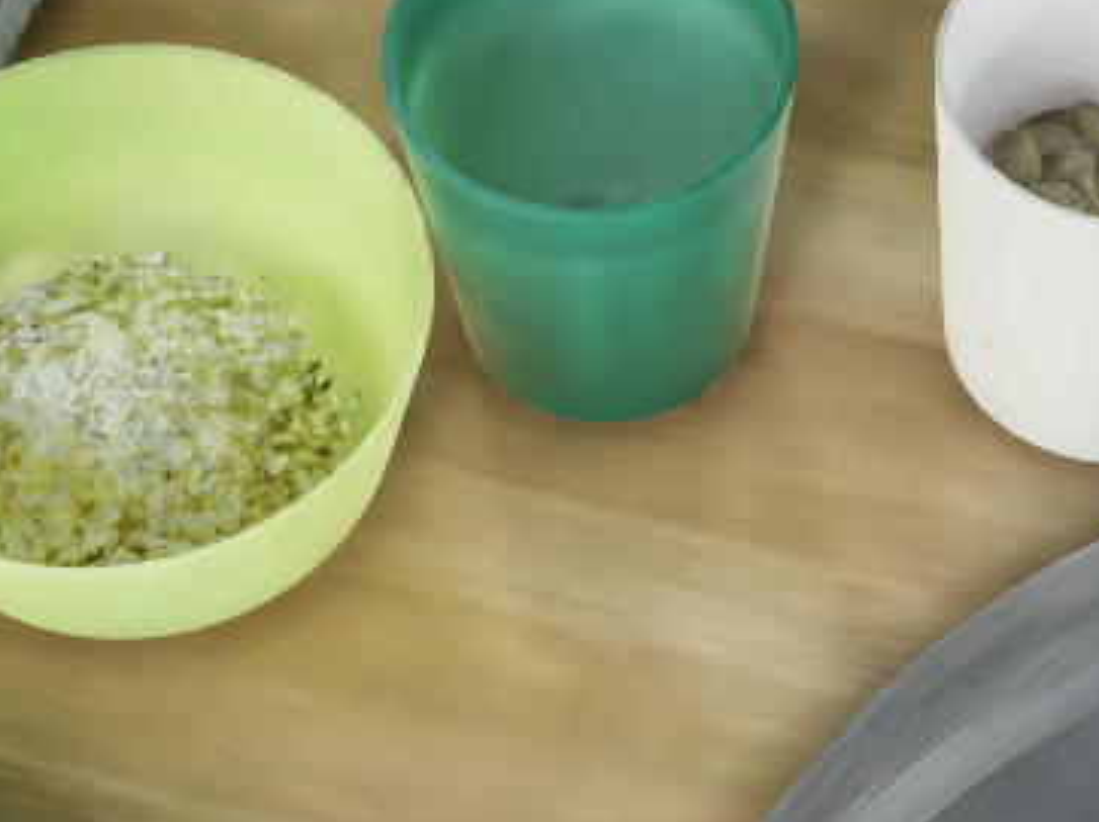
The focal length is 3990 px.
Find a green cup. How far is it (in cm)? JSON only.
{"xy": [626, 144], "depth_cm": 78.7}
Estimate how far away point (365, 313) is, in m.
0.776
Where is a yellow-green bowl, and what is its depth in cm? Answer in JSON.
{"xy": [171, 168], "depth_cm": 78.5}
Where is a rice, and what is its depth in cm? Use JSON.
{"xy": [50, 477], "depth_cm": 76.4}
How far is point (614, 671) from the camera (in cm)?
74.2
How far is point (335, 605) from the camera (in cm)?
75.4
